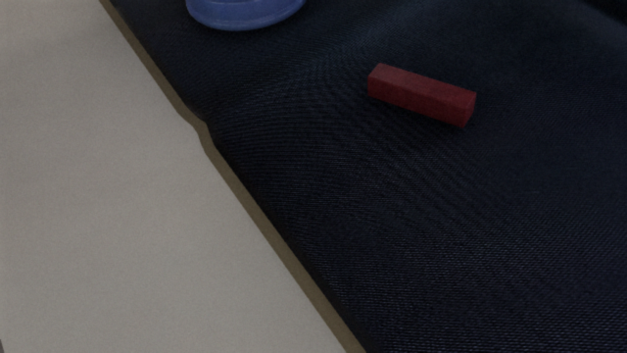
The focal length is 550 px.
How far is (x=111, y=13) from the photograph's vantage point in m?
0.308

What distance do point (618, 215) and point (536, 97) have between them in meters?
0.064

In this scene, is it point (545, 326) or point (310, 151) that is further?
point (310, 151)

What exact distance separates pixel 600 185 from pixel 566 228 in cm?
2.5

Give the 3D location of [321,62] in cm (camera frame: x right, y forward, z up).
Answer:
(0.4, 26.2, 5.4)

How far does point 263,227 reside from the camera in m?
0.203

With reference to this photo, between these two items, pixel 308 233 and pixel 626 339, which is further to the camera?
pixel 308 233

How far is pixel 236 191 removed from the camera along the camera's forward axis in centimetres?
21.5

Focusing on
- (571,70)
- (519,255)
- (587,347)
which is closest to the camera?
(587,347)

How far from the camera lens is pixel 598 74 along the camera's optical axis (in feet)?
0.787

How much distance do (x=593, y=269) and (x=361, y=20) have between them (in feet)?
0.538

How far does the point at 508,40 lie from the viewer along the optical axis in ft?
0.854

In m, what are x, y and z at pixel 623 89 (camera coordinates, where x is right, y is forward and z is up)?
(0.131, 0.232, 0.037)

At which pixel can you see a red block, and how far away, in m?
[437,95], 0.221 m

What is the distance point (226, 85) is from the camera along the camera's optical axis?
10.11 inches

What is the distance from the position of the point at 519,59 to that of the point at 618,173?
2.85 inches

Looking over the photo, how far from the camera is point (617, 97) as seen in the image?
0.753ft

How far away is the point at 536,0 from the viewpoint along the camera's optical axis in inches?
11.00
